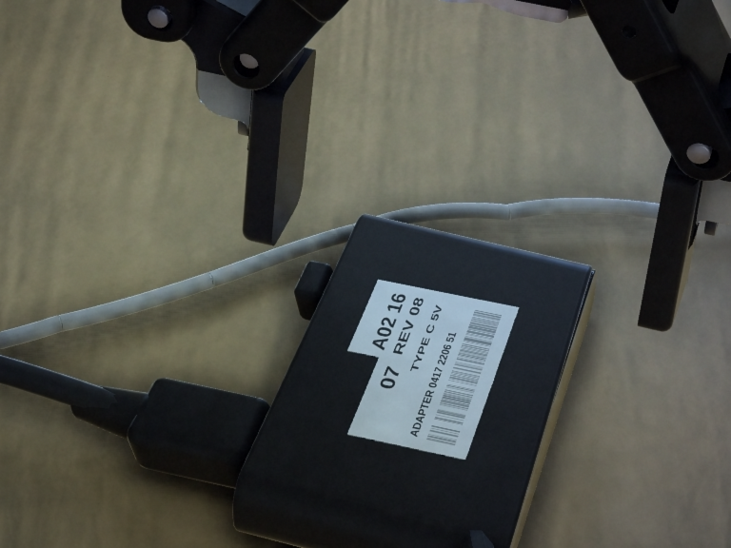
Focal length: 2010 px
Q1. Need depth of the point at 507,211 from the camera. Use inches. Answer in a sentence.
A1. The range from the camera to the point at 507,211 is 18.0 in.

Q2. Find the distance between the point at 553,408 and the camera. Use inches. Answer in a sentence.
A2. Looking through the camera, the point at 553,408 is about 16.1 in away.

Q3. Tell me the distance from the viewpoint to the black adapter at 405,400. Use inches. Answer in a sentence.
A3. The black adapter at 405,400 appears at a camera distance of 15.9 in.

